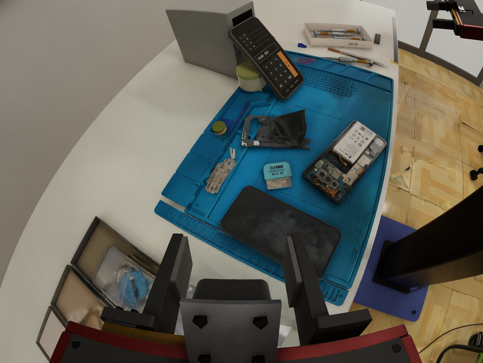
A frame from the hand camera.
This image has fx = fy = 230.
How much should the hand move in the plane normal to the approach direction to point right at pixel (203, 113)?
left: 6.9 cm / up: 2.3 cm

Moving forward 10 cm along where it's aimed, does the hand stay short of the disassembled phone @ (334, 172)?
yes

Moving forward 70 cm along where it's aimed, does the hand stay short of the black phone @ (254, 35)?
no

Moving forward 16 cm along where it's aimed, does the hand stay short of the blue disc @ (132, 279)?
no

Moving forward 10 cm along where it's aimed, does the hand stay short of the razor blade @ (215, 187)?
yes

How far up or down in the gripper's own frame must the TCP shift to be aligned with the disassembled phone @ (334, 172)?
down: 2.8 cm

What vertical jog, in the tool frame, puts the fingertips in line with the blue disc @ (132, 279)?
down: 14.5 cm

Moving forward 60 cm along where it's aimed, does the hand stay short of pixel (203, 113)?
no

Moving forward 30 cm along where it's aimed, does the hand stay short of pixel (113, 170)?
no

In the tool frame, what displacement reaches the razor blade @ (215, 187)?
left: 3.4 cm / down: 5.7 cm / forward: 18.5 cm

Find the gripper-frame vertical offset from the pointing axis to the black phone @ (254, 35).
up: 17.0 cm

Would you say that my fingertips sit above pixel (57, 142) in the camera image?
no

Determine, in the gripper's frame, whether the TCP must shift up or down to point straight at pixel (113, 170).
down

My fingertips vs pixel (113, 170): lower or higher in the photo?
lower

